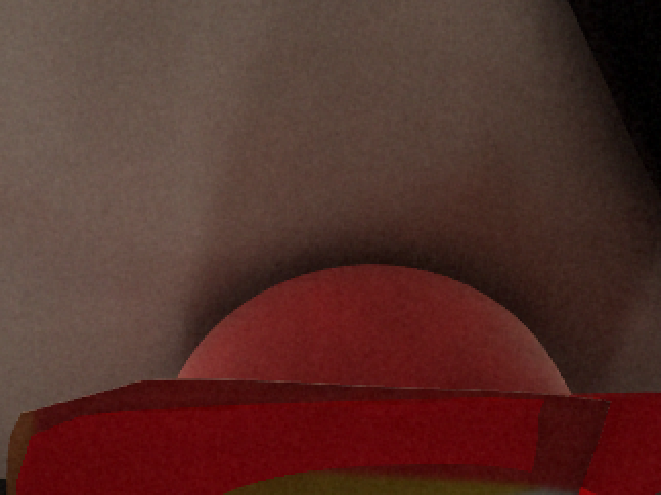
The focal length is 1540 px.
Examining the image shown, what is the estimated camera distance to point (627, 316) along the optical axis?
0.18m

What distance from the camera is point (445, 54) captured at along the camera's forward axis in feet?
0.57

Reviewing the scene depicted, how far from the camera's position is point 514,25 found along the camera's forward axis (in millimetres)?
173

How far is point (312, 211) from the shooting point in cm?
18.0

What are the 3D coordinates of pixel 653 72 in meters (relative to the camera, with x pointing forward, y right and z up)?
(0.164, 0.035, 0.019)

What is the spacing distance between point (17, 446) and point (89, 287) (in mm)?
58

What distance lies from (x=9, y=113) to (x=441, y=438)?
0.07 metres

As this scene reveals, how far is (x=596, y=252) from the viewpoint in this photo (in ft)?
0.60

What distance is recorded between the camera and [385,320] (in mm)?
158

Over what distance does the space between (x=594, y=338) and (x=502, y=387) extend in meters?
0.05

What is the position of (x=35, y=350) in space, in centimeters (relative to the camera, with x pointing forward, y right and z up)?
(18.4, -3.5, -1.2)

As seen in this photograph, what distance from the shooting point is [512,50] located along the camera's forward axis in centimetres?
17.4

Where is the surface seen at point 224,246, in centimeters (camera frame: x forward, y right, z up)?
(18.1, -1.2, 0.0)

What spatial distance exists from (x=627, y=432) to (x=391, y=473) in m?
0.02

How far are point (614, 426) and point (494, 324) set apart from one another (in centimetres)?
4.1

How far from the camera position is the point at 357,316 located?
0.16 m

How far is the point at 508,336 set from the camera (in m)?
0.16
